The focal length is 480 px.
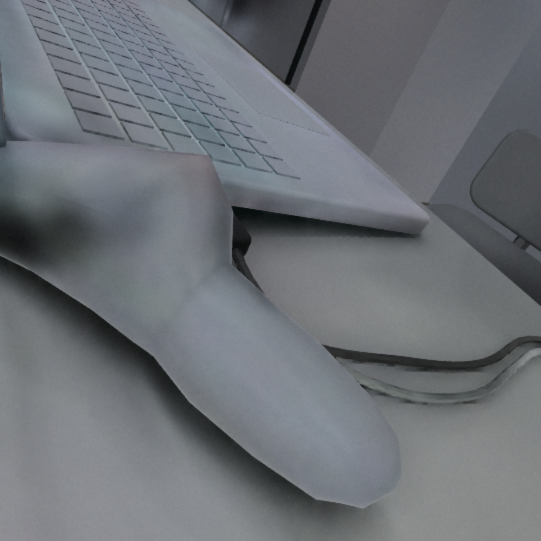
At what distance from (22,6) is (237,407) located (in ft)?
0.887

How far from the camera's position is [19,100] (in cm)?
17.8

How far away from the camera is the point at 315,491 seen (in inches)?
4.41

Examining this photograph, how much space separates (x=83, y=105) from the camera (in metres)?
0.198

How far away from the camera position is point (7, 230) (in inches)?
5.54

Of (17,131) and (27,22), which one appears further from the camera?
(27,22)

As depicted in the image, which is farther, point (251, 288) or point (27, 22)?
point (27, 22)

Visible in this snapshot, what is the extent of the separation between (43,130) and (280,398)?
0.125 meters

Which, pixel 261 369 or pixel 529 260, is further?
pixel 529 260

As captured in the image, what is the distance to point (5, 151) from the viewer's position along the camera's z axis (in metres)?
0.150

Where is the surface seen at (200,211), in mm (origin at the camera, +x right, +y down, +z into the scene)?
(-19, -16, 130)

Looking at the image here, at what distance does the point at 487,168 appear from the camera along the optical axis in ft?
4.350

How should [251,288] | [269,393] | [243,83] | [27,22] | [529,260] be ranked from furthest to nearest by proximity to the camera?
[529,260]
[243,83]
[27,22]
[251,288]
[269,393]

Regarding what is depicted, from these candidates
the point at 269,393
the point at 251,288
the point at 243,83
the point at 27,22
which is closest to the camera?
the point at 269,393

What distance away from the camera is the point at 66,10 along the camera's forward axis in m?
0.303

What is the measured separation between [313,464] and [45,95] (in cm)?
17.0

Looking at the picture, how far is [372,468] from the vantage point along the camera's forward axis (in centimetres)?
10.9

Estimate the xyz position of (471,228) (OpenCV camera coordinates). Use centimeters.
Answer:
(53.2, -11.1, 127.0)

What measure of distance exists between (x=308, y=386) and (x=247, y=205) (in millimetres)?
123

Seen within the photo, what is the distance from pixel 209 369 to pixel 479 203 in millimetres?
1379

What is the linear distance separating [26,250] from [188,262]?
5.0 cm

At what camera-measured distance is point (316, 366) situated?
119mm

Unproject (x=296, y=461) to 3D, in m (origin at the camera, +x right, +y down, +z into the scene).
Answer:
(0.006, 0.044, 0.111)
